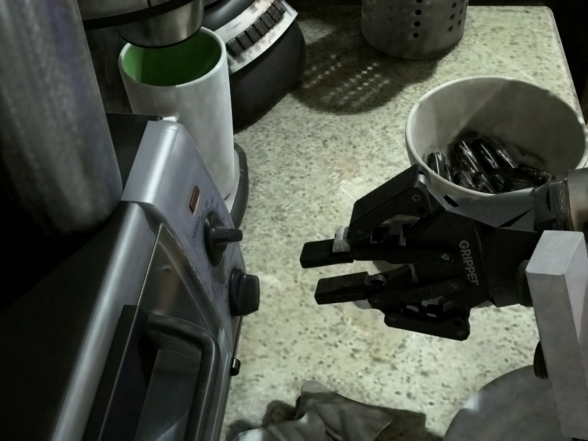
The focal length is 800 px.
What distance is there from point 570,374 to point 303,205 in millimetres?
350

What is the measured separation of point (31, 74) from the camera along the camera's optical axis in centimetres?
36.4

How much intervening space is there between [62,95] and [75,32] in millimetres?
30

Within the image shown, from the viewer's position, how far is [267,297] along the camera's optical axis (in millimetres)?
681

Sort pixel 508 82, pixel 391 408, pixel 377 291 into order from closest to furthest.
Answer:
1. pixel 377 291
2. pixel 391 408
3. pixel 508 82

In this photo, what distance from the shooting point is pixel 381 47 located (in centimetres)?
89.2

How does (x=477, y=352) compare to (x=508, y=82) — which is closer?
(x=477, y=352)

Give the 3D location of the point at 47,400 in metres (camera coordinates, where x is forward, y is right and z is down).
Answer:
(0.386, -0.119, 0.087)

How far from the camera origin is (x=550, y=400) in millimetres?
597

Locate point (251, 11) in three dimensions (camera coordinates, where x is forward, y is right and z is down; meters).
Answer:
(0.796, -0.043, -0.208)

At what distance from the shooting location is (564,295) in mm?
412

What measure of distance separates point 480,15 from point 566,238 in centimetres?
57.6

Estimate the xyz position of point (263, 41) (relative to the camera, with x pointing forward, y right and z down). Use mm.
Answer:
(797, -31, -178)

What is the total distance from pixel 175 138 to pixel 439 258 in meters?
0.187

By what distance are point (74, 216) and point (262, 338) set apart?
0.257 m

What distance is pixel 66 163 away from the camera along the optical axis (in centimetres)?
40.9

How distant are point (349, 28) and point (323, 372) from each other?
0.458m

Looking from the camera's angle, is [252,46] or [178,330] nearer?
[178,330]

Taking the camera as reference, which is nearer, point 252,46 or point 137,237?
point 137,237

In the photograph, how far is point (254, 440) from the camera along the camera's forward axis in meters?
0.565

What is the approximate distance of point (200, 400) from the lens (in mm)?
386

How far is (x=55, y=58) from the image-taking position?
1.210 feet

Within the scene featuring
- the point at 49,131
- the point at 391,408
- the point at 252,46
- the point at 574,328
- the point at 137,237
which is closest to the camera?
the point at 49,131
